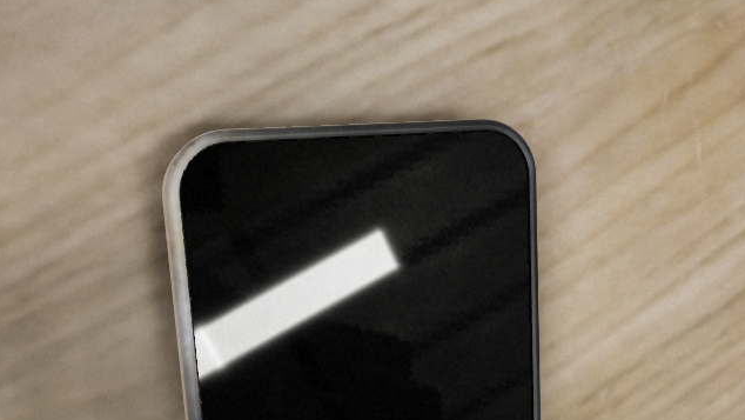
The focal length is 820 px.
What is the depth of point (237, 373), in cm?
16.6
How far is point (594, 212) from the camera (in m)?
0.20
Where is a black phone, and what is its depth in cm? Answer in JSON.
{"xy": [430, 357], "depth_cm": 17.8}
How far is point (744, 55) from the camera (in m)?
0.21
